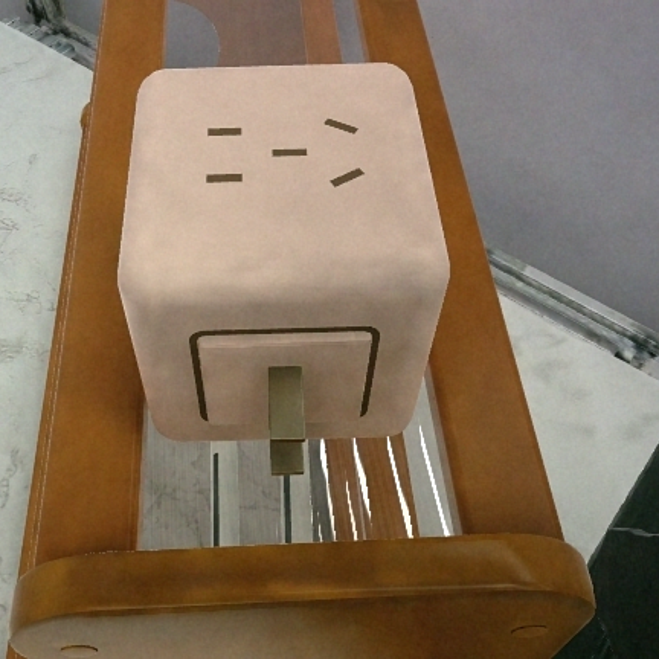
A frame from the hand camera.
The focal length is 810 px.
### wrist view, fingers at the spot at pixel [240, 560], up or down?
down

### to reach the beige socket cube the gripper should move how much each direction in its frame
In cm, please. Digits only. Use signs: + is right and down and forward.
[-0.8, -0.9, +4.1]

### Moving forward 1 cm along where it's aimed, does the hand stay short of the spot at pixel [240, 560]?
yes

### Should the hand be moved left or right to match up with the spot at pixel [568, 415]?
right

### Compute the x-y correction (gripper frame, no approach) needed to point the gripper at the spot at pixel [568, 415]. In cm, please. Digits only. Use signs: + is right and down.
[+19.2, +21.1]

